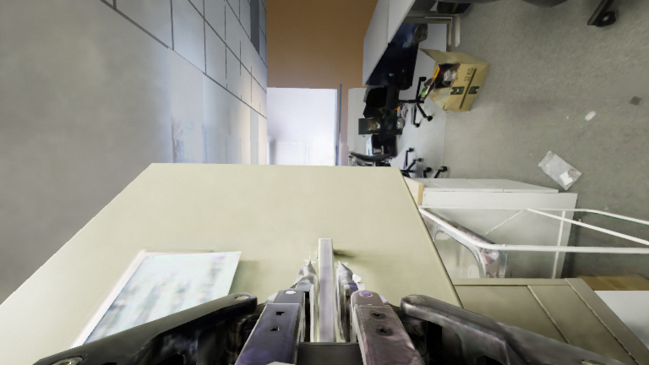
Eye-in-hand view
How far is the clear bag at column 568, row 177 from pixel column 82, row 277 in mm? 1998 millimetres
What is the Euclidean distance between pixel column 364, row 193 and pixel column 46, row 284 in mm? 258 millimetres
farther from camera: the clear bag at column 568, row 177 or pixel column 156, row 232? the clear bag at column 568, row 177
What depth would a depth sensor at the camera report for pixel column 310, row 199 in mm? 241 millimetres
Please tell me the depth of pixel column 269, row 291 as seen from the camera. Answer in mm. 164 millimetres
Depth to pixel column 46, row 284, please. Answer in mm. 164 millimetres
